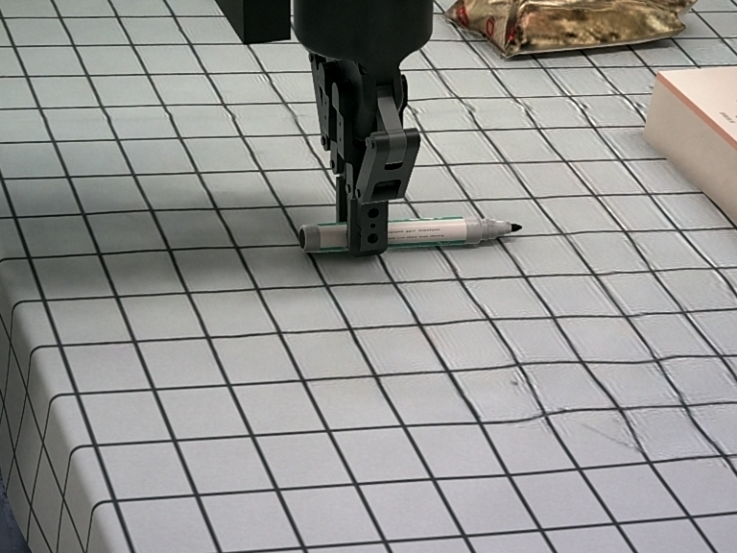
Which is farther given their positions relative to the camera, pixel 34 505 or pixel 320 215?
pixel 320 215

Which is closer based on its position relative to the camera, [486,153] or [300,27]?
[300,27]

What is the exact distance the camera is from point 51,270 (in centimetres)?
129.8

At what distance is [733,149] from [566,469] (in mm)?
334

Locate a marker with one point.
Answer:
[404,232]

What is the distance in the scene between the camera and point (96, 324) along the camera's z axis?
1250 mm

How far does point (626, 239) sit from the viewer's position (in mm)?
1399

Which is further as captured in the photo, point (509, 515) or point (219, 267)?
point (219, 267)

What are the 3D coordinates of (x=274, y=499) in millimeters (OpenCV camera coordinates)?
(-44, 104, 1121)

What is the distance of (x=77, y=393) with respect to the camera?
1.188 meters

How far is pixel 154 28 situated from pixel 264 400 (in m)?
0.481

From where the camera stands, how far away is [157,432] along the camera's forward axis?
3.816ft

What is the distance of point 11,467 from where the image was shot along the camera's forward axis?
125.5cm

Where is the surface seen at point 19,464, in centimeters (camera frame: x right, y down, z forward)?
(-17.9, 9.6, 123.9)

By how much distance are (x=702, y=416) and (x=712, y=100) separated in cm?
31.2

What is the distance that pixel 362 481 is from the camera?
1.142m

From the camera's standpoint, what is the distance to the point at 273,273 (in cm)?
132.0

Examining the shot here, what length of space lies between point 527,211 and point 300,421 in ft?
0.951
